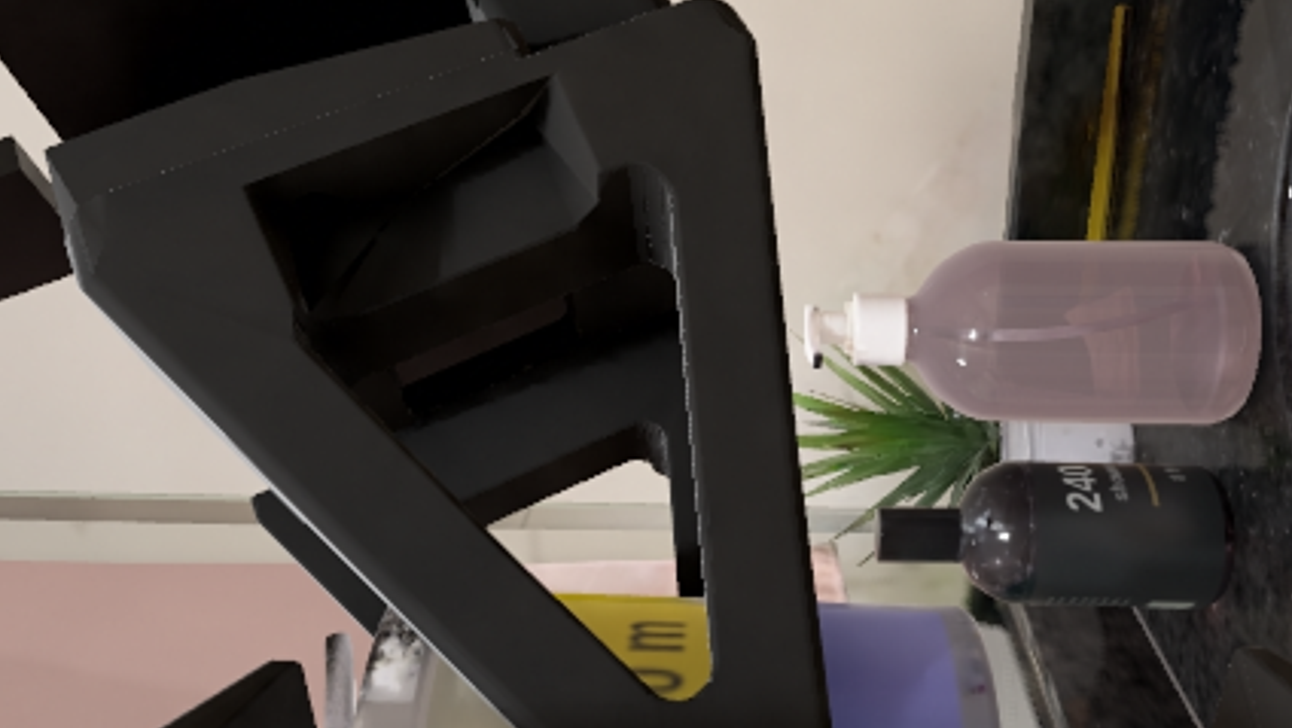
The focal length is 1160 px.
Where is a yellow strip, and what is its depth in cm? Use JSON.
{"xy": [1116, 74], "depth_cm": 59.5}
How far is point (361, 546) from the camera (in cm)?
9.9
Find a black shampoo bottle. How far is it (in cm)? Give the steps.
Position in the image: (1028, 558)
Edges: (966, 531), (1237, 538)
Span in pixels = √((1237 − 966)² + (538 − 531)²) = 271 px
Real span ≈ 10.6 cm
Distance from the camera = focal length × real span ÷ span in pixels = 1160 × 10.6 ÷ 271 = 45.4 cm
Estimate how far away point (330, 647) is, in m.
0.117
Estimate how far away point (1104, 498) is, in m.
0.462
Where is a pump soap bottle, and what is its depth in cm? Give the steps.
Position in the image: (1040, 303)
Edges: (908, 332), (1261, 332)
Span in pixels = 1261 − 908 = 353 px
Real span ≈ 13.2 cm
Distance from the camera = focal length × real span ÷ span in pixels = 1160 × 13.2 ÷ 353 = 43.4 cm
